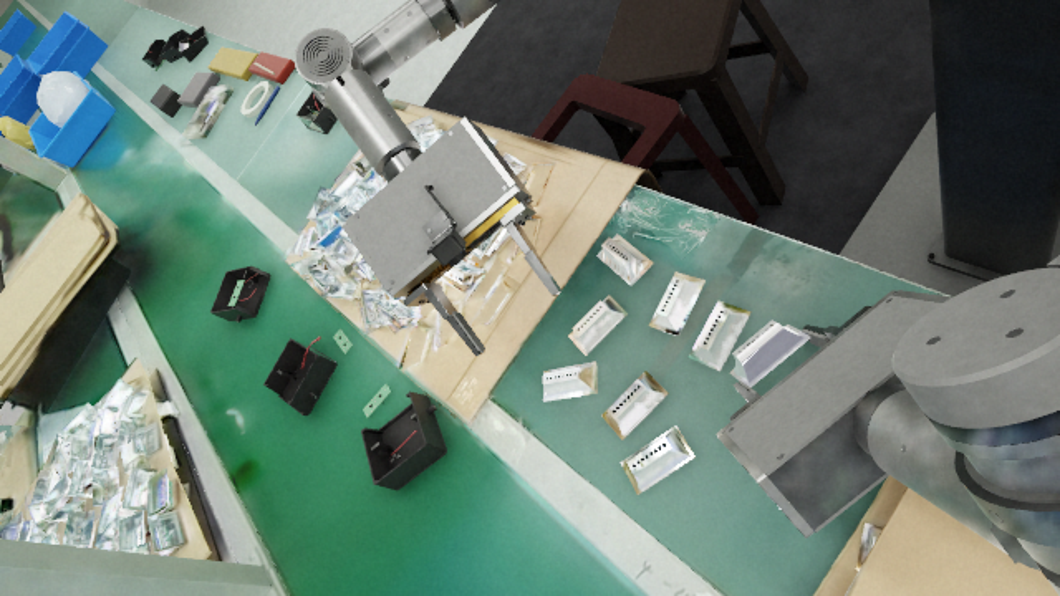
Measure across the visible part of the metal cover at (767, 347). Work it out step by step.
True span ~ 6.2 cm
Endpoints: (733, 376), (793, 327)
Span in pixels = sqrt((793 - 733)**2 + (376 - 327)**2) = 77 px
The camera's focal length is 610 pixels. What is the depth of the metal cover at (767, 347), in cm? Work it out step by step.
Distance from the camera = focal length * true span / span in pixels = 610 * 6.2 / 77 = 49.1 cm
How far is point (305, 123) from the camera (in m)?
1.202
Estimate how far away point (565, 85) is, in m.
2.028
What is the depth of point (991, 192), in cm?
90.7
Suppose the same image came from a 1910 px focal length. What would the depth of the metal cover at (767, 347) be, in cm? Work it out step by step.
Distance from the camera = focal length * true span / span in pixels = 1910 * 6.2 / 77 = 153.8 cm
